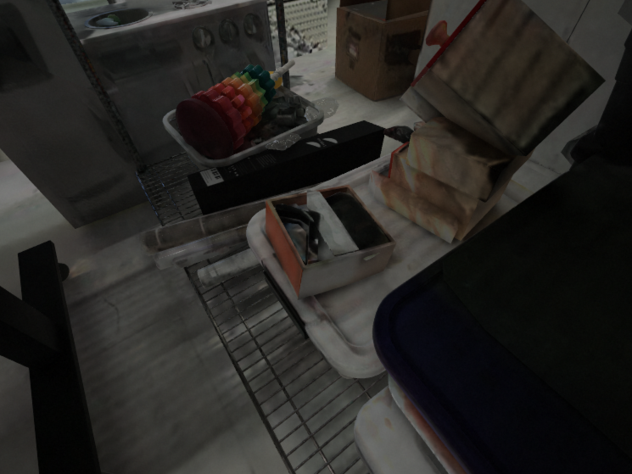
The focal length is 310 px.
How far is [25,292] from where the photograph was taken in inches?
26.47

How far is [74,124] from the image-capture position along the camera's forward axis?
762mm

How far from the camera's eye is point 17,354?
0.516 m

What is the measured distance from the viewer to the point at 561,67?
0.301m

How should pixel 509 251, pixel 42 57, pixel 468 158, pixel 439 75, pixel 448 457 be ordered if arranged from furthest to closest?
pixel 42 57 > pixel 468 158 > pixel 509 251 > pixel 439 75 > pixel 448 457

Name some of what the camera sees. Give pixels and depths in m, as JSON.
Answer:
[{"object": "black strip", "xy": [285, 209], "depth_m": 0.415}, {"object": "dark blue slab", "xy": [450, 361], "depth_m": 0.281}, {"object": "stacking gear", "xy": [240, 89], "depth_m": 0.700}, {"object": "stacking toy", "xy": [195, 131], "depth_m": 0.665}, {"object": "small open box", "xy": [304, 283], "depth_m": 0.370}]

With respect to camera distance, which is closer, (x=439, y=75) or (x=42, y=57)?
(x=439, y=75)

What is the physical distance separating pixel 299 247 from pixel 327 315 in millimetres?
92

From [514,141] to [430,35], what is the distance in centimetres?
15.1

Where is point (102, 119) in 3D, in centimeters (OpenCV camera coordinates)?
(-55.2, -30.2, 79.0)

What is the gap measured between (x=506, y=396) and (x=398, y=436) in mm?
107

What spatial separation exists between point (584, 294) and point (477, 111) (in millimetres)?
214

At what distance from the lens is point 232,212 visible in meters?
0.673

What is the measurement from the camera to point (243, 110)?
70.3cm

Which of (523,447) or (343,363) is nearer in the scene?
(523,447)

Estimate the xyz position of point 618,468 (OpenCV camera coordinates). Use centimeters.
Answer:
(22.3, 17.1, 23.2)

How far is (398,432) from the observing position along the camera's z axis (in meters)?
0.303

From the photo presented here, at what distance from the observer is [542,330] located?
292mm
